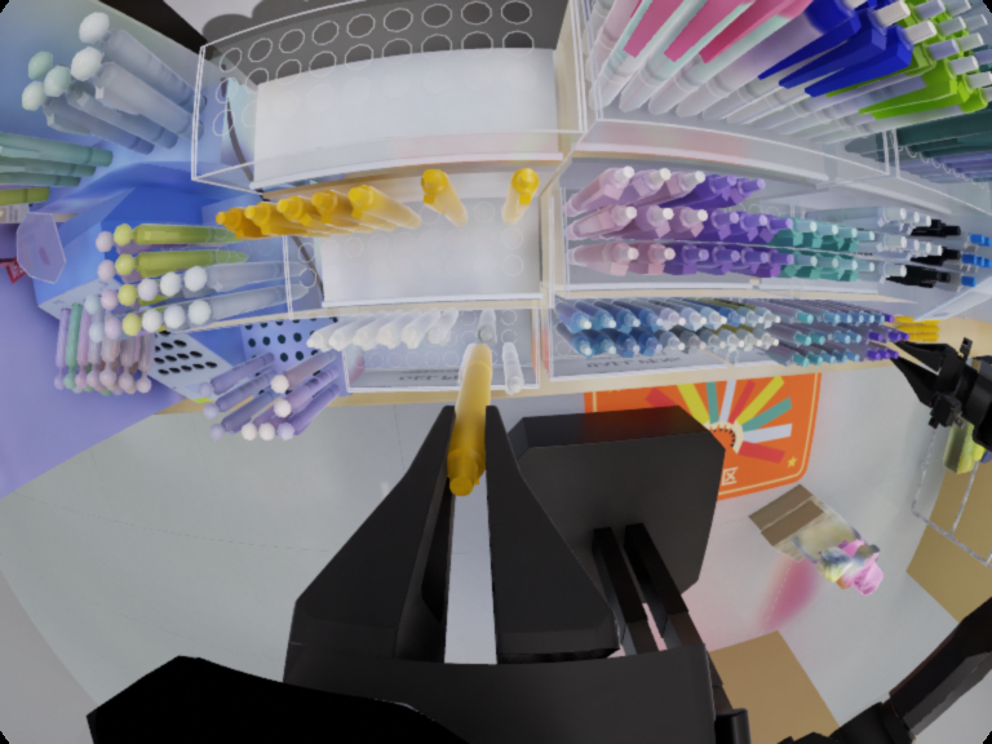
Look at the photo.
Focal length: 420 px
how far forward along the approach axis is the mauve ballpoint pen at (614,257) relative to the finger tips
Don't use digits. Seventy-three millimetres.
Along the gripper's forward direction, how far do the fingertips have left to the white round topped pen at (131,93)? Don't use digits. Sixty-seven millimetres.
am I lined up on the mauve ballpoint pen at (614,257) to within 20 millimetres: Nope.
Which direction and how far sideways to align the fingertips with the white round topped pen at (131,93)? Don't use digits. One hundred thirty-eight millimetres to the left.
